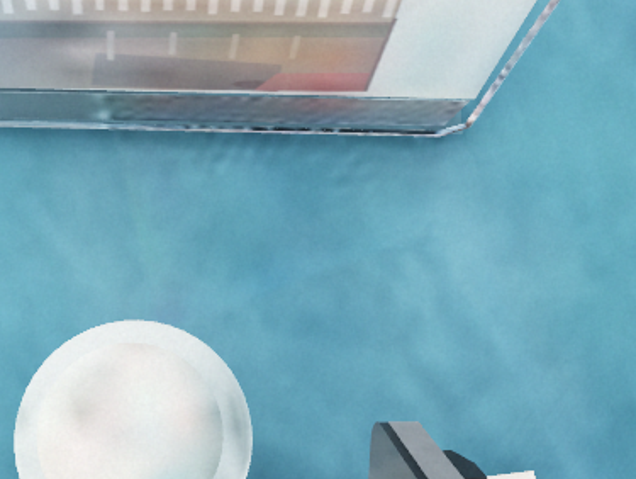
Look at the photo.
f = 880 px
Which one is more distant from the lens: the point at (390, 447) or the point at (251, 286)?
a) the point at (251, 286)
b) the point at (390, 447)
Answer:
a) the point at (251, 286)
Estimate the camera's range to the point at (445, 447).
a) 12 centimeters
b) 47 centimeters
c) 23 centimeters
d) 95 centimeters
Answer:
c) 23 centimeters
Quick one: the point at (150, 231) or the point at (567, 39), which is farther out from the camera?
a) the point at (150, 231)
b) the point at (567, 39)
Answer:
b) the point at (567, 39)
